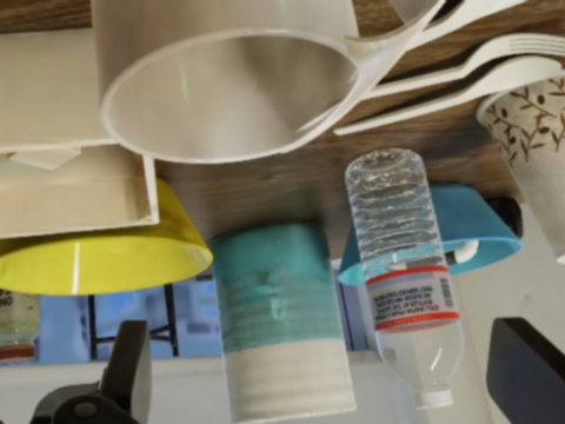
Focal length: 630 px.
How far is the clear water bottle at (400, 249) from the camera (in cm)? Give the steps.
Physical span ≈ 18.1 cm
Edge pixels: (379, 150), (431, 389)
Apparent span = sqrt((431 - 379)^2 + (389 - 150)^2) = 245 px
Depth = focal length * physical span / apparent span = 630 * 18.1 / 245 = 46.5 cm
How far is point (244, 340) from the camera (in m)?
0.63
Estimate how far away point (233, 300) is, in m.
0.64
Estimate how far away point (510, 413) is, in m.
0.15
